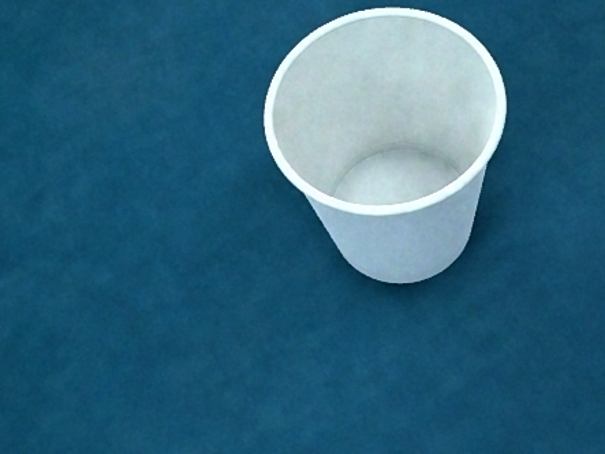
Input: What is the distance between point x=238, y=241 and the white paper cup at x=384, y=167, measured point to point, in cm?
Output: About 6.5 cm apart.
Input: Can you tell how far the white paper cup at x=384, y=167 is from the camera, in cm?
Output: Its depth is about 33.3 cm.
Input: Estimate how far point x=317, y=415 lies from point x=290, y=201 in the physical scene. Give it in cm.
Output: 8.6 cm
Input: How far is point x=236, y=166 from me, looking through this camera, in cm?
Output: Somewhere near 35.2 cm.
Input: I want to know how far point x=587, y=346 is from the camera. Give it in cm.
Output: About 29.6 cm from the camera.
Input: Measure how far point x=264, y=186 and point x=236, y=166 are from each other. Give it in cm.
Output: 1.6 cm or so.
